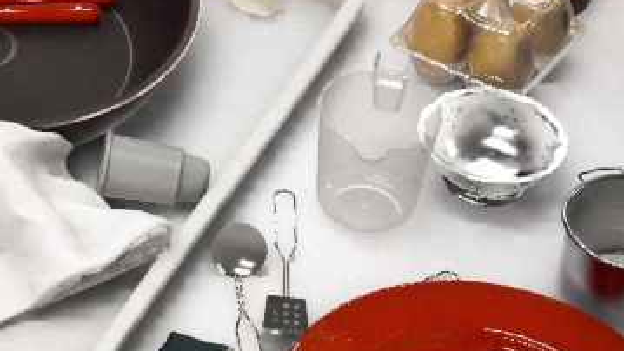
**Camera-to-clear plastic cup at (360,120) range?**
About 2.63 m

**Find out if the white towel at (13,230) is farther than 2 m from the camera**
Yes

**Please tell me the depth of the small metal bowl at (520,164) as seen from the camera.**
About 2.67 m

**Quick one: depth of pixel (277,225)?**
About 2.61 m

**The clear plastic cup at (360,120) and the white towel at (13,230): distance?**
About 0.26 m

